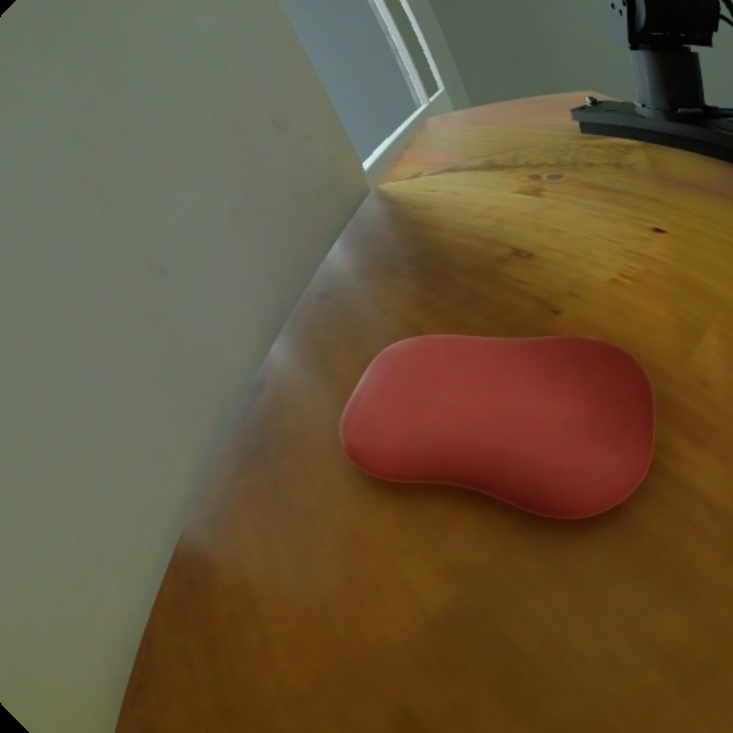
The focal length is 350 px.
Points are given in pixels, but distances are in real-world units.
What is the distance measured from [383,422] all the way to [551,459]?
0.04 metres

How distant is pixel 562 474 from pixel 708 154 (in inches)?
11.42

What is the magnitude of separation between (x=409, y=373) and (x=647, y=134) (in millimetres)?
300

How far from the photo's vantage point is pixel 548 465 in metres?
0.07

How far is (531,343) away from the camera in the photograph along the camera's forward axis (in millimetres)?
88

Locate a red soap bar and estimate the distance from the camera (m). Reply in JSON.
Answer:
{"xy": [556, 439], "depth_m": 0.068}

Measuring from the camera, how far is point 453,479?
78 mm

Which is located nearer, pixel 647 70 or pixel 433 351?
pixel 433 351

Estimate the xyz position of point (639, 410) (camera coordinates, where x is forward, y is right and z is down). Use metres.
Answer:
(0.063, 0.061, 0.010)

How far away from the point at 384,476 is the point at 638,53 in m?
0.33

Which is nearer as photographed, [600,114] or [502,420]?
[502,420]

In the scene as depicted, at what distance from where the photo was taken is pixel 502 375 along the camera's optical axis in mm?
85

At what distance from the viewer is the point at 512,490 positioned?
0.07 m

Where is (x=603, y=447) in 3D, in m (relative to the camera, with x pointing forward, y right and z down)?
(0.061, 0.049, 0.017)

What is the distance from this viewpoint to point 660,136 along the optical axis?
6.65 inches

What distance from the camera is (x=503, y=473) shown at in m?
0.07

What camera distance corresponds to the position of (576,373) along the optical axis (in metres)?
0.07

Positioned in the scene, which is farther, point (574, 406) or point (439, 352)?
point (439, 352)
